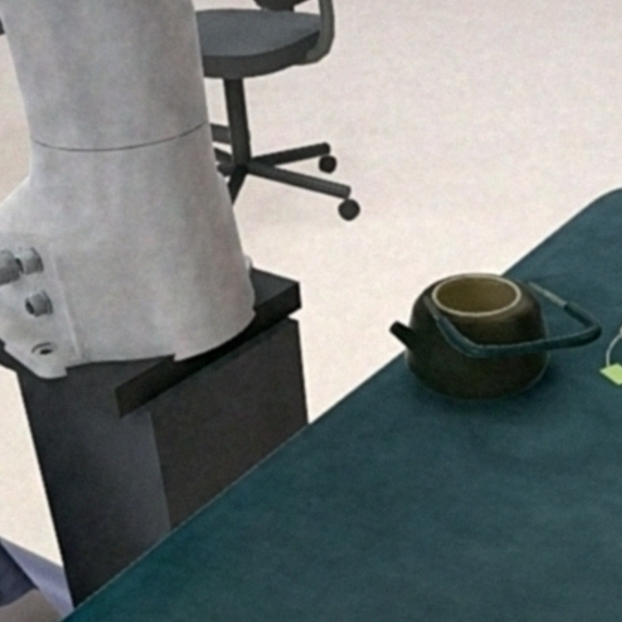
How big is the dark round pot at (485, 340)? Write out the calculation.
Real size: about 9.8 cm
Edges: (416, 379), (545, 290)
Size in pixels = sqrt((545 - 416)^2 + (379 - 290)^2) = 157 px
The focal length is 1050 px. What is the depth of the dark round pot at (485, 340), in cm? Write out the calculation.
Depth = focal length * real size / size in pixels = 1050 * 9.8 / 157 = 65.5 cm
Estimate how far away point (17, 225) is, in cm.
67.9
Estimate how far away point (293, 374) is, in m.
0.769
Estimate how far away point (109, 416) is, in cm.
68.5
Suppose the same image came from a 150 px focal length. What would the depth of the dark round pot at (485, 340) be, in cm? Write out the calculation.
Depth = focal length * real size / size in pixels = 150 * 9.8 / 157 = 9.4 cm
